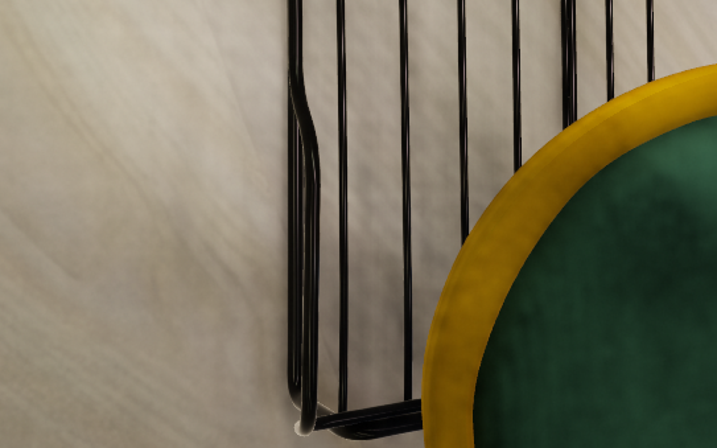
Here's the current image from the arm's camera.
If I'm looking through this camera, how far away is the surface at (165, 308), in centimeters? 17.6 centimeters
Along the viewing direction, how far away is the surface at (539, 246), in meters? 0.111 meters
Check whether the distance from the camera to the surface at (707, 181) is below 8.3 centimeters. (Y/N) N
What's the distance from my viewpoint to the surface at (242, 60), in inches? 7.4 inches
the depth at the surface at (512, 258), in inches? 4.3 inches
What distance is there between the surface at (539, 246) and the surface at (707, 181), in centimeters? 3.0 centimeters
